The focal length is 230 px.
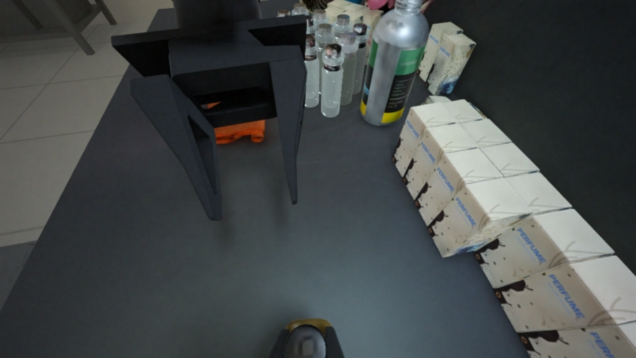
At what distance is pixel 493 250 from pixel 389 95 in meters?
0.229

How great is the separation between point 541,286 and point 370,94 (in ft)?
0.940

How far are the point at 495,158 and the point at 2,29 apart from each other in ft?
6.665

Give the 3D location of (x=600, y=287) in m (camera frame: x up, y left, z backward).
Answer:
(-0.072, -0.188, -0.153)

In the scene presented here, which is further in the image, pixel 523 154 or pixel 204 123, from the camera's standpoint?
pixel 523 154

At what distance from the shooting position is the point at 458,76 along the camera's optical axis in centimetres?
40.6

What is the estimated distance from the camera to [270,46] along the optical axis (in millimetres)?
130

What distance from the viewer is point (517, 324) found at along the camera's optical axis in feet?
0.689

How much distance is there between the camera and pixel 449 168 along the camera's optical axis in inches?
8.61

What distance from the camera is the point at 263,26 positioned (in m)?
0.128

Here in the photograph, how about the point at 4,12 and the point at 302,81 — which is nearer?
the point at 302,81

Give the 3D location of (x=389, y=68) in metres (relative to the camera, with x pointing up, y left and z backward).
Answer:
(0.145, -0.094, -0.302)

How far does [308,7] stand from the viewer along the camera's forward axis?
21.91 inches

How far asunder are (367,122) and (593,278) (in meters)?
0.300

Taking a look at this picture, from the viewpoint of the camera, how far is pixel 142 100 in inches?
4.43

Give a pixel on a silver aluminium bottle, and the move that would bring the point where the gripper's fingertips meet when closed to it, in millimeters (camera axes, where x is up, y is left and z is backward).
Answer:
(386,63), offset (218, -93, -201)

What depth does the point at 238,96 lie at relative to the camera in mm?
166

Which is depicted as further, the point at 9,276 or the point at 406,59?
the point at 9,276

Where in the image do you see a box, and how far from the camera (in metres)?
(463, 53), 0.372 metres
